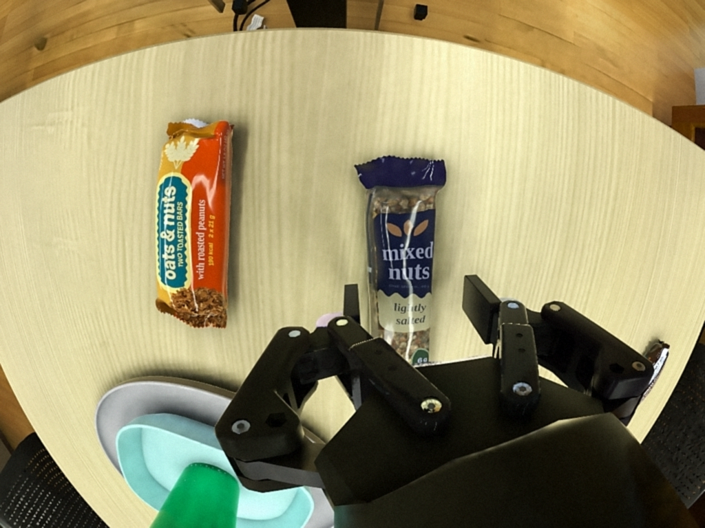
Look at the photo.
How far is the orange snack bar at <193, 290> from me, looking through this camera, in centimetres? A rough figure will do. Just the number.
16

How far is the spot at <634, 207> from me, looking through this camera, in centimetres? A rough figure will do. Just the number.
18

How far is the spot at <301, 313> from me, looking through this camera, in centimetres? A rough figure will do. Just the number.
19

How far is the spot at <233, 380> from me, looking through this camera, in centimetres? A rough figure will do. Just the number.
21

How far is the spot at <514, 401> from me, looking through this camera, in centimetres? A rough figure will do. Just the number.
7

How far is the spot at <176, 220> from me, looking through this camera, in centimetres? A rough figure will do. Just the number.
15

